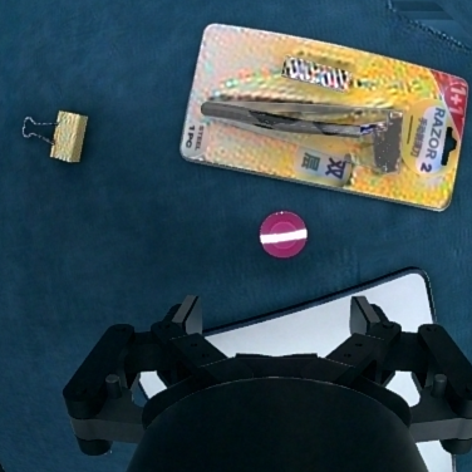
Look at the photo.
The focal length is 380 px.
the pink magnet @ (291, 231) width, estimated	3.0 cm.
true distance the pink magnet @ (291, 231) to the packaged razor @ (250, 80)	9.9 cm.
the pink magnet @ (291, 231) camera depth	24.2 cm.
